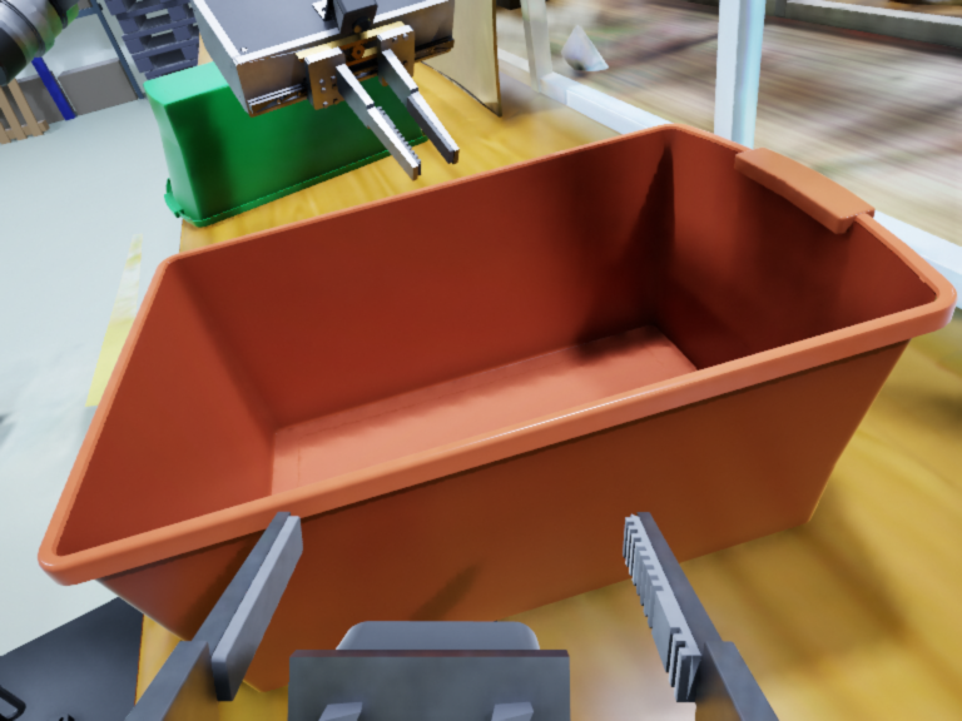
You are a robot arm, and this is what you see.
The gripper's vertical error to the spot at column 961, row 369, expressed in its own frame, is 1.4 centimetres down.
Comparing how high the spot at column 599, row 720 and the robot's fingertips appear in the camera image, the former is lower.
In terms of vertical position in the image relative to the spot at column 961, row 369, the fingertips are further down.
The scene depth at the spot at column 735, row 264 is 35.1 centimetres.
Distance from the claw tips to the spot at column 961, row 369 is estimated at 34.7 centimetres.
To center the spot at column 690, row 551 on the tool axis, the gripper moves 10.4 centimetres to the right and 7.4 centimetres down.
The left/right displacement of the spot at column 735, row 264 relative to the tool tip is 14.7 centimetres to the right.
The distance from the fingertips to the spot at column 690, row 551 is 16.2 centimetres.
